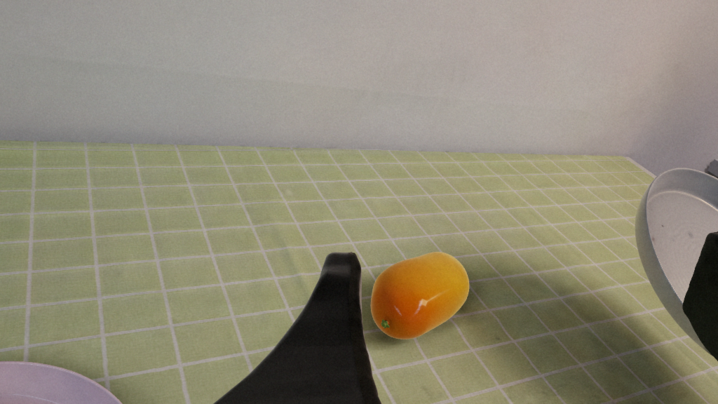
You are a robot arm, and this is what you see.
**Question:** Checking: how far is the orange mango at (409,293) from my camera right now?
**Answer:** I'd say 43.2 cm.

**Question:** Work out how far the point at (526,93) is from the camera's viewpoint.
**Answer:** I'd estimate 80.2 cm.

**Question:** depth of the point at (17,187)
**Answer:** It's about 51.1 cm away.

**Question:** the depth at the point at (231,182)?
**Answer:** Somewhere near 60.3 cm.

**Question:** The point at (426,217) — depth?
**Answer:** 63.9 cm, roughly.

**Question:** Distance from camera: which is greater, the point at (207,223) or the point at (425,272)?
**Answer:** The point at (207,223), it's more distant.

